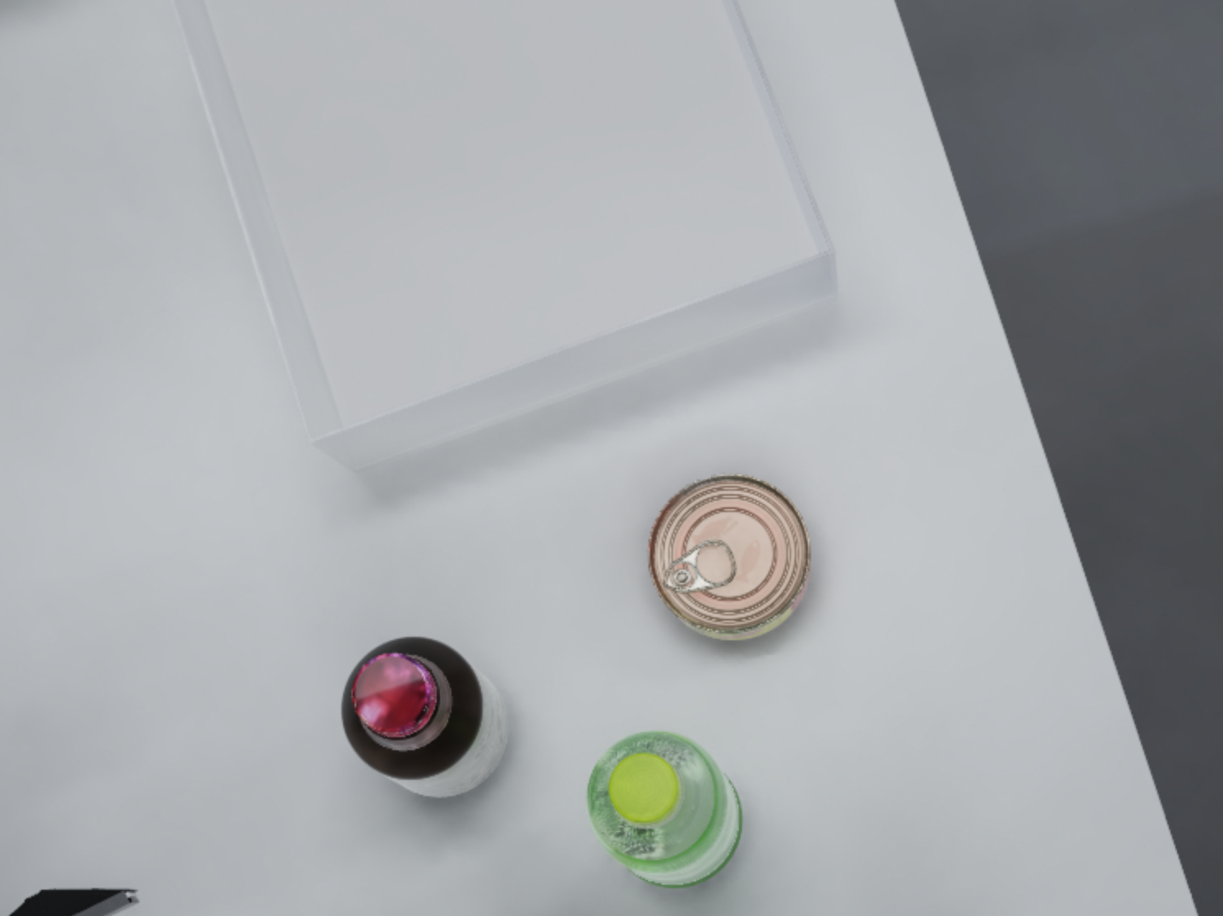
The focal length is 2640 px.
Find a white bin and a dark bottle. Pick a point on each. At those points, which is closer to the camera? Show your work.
White bin: at (598, 189), depth ≈ 134.3 cm
Dark bottle: at (450, 759), depth ≈ 119.2 cm
Depths: 119.2 < 134.3
Closer to the camera: dark bottle
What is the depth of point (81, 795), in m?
1.305
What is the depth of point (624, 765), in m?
1.118
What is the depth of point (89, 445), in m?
1.349
